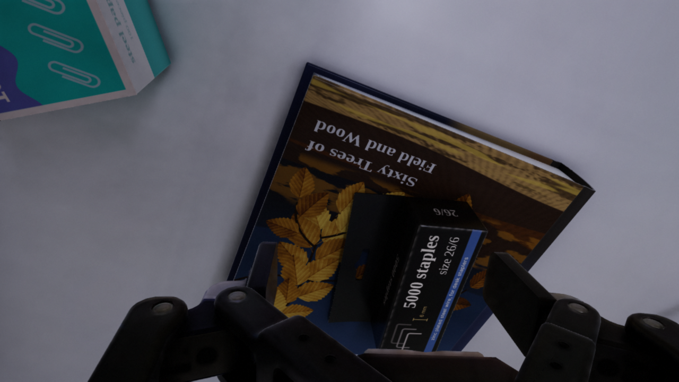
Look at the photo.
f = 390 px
The gripper must shift which way to line up with the spot at <138, 78>, left or right? Answer: left
In which direction and by how much should the end effector translate sideways to align with the spot at <606, 50>? In mm, please. Answer: 152 mm to the right
After a 60 mm push forward along its pointing axis, is the end effector still shy of the spot at <678, 193>? Answer: yep
